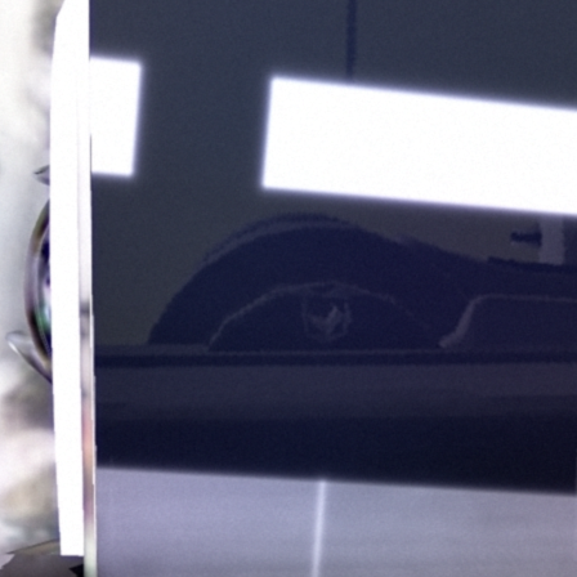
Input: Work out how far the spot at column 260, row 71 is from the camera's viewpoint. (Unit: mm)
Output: 110 millimeters or so.
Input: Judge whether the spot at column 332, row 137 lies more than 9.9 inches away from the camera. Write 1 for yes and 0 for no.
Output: 0
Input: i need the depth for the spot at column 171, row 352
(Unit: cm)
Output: Estimated at 11.3 centimeters.
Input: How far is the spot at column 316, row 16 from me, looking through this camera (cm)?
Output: The camera is 11.0 centimeters from the spot at column 316, row 16.
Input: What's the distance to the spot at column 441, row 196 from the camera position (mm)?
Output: The camera is 111 millimeters from the spot at column 441, row 196.
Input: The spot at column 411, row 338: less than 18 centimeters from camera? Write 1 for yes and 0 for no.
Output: 1
